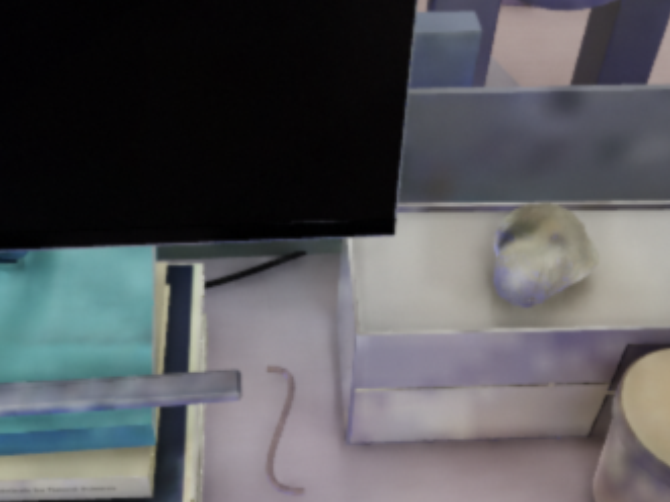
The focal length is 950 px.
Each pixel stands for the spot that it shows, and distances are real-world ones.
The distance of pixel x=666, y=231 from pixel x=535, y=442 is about 17.0 cm.
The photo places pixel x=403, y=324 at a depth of 57.2 cm.
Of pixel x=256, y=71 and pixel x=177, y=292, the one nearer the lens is pixel x=256, y=71.
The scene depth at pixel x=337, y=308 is 72.7 cm.
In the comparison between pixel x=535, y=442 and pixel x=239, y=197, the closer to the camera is pixel x=239, y=197.
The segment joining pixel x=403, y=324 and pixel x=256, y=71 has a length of 19.7 cm.
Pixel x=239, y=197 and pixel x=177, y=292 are 18.9 cm apart.
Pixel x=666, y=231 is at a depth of 64.0 cm.
